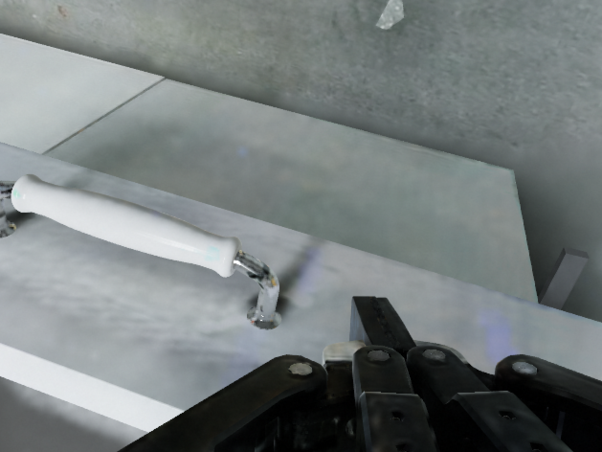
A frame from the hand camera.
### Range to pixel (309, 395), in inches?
4.4 in.

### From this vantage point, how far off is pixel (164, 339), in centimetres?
20.6 cm.

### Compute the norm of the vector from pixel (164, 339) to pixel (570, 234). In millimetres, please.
988 mm.

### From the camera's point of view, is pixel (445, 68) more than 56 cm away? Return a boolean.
True

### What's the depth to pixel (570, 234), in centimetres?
102.3 cm.

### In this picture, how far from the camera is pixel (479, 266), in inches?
24.5 in.

